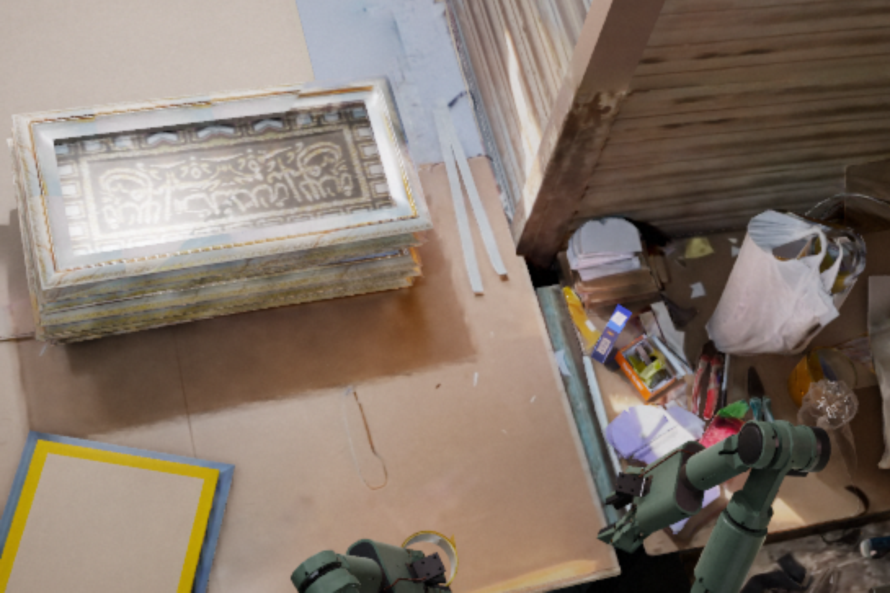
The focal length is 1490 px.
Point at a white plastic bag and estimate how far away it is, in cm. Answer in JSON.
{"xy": [774, 316], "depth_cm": 234.2}
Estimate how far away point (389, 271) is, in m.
2.209
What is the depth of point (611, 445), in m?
2.291
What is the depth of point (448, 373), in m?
2.263
